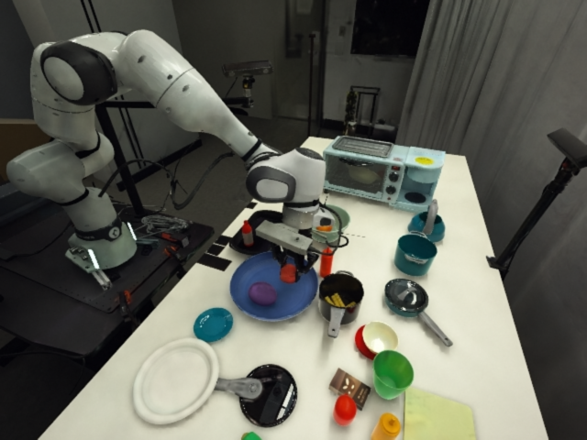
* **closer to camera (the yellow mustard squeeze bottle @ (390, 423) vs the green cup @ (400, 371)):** the yellow mustard squeeze bottle
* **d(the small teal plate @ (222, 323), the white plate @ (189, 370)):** 13.1 centimetres
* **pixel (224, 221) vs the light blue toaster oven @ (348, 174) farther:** pixel (224, 221)
